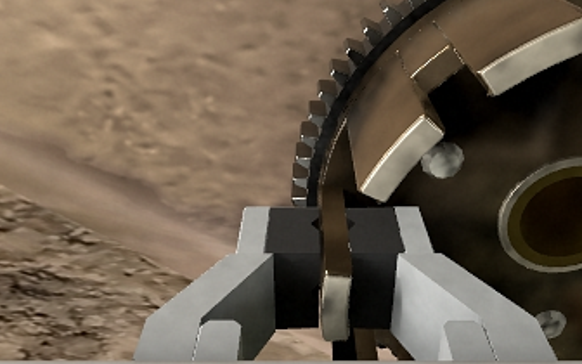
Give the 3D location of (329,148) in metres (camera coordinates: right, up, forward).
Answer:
(0.008, 0.007, 0.111)

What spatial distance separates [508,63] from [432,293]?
3.8cm

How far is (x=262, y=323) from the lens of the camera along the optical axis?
98 millimetres

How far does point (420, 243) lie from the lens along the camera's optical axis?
0.097m

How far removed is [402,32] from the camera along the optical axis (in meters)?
0.103

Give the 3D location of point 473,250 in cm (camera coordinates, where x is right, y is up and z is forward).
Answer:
(4.0, -1.5, 12.2)

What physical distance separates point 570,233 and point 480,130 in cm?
4.0

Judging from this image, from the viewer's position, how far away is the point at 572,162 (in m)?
0.109

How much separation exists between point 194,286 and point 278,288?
1.8 centimetres

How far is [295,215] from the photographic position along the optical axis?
0.105 meters

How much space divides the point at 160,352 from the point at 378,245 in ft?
0.135

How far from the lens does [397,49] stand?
100 millimetres

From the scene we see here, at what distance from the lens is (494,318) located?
0.079 meters

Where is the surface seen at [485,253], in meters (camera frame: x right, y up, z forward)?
(0.043, -0.016, 0.122)

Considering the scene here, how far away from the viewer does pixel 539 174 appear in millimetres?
110

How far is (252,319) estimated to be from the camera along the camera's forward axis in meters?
0.094

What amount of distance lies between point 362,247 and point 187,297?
3.1cm
